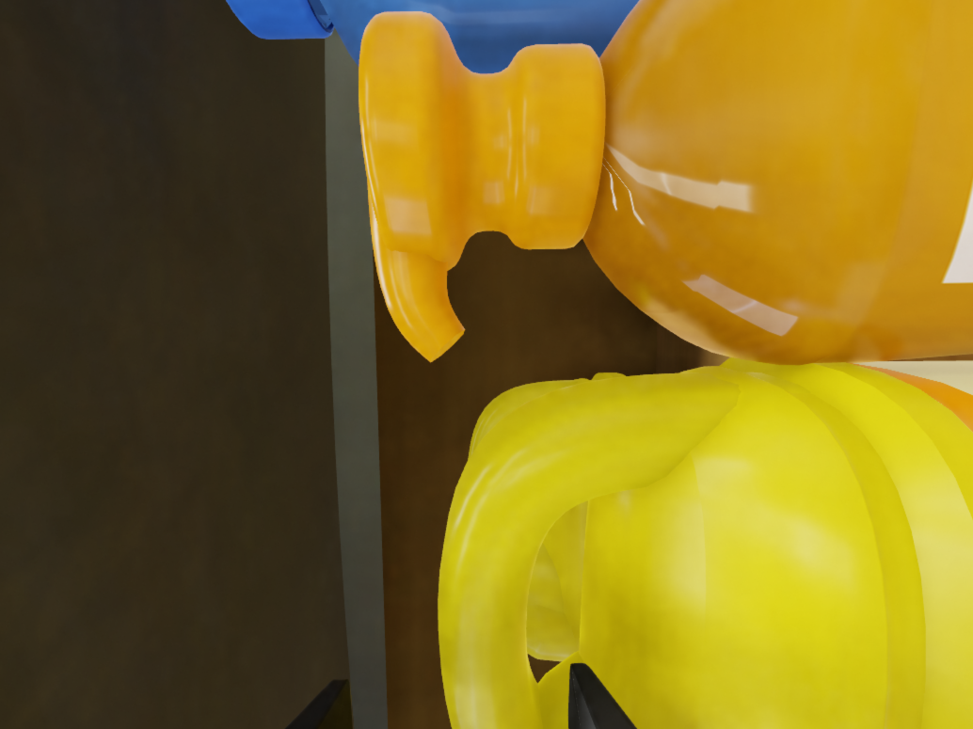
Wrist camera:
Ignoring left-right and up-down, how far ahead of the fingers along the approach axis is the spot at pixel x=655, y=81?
0.8 cm.
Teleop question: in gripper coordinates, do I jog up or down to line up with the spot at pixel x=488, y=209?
Up.
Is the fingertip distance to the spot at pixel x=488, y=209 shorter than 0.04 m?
No.
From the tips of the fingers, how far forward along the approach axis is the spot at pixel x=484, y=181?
1.3 cm.
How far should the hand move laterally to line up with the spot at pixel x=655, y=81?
Right 3.3 cm.
